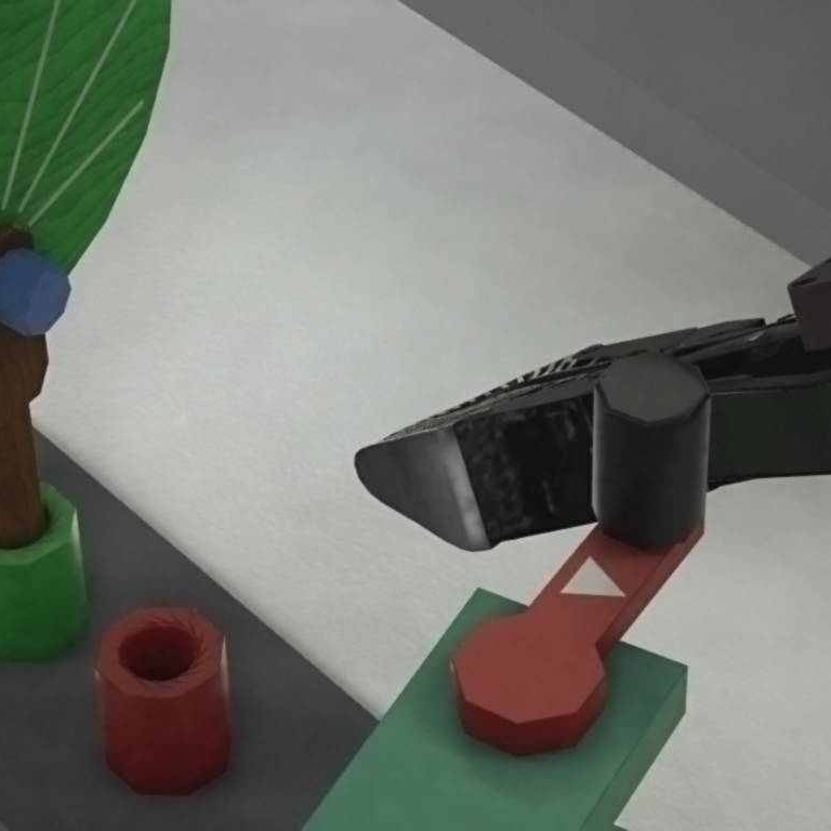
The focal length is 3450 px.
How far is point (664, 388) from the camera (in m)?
0.570
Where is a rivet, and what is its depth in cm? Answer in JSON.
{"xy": [22, 294], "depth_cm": 84.6}
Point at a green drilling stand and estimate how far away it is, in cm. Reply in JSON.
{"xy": [477, 730], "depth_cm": 56.5}
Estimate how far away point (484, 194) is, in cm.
110.0
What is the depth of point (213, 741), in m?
0.898
